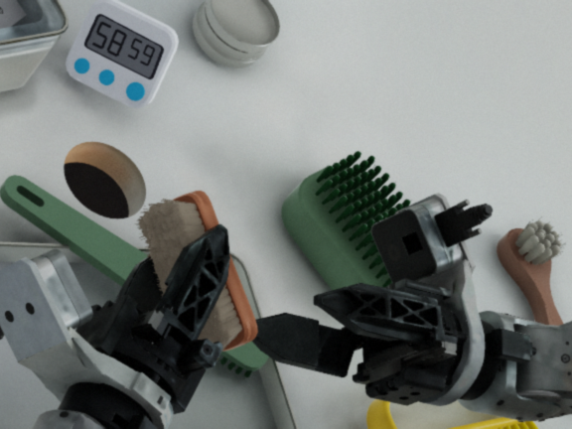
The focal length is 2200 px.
the reddish-brown brush near 522,256 further from lens than the green handled brush near 53,215
(yes/no)
Answer:
yes
how far is it point 415,272 to the green handled brush near 53,215
Round it.
Answer:
0.2m
How much distance separates the camera from the white digital timer near 138,42? Round it.
Answer:
1.4m
Under 2m from the camera, point 394,329? (yes/no)
Answer:
yes
In this image, which is closer: point 415,272 or point 57,356?
Answer:
point 57,356
how far away is point 201,399 from the camera in this shot
Round it.
Answer:
1.4m
